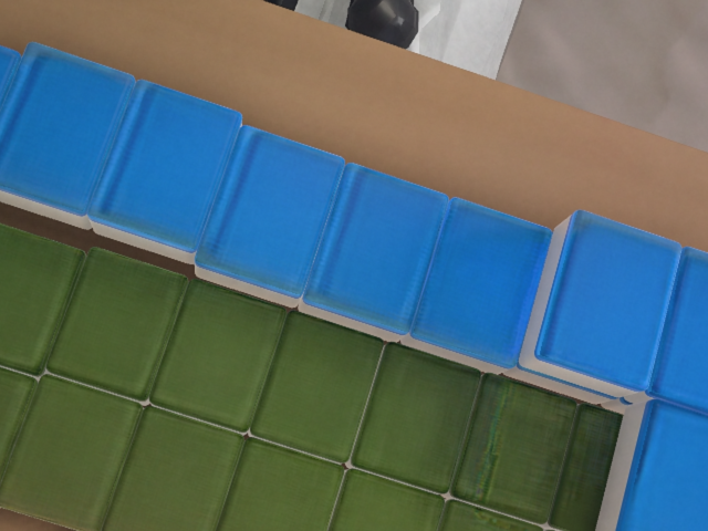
[request] The green row tile near (190, 467) is how far from the camera? Tell me briefly.
[reply] Looking through the camera, the green row tile near (190, 467) is about 0.309 meters away.
[request] Is the spot at (460, 3) less than 0.5 meters out from the lens? True or false?
[reply] false
[request] What's the length of the vector from the spot at (435, 486) to the green row tile near (190, 467)? Tell me briefly.
[reply] The distance from the spot at (435, 486) to the green row tile near (190, 467) is 0.067 meters.
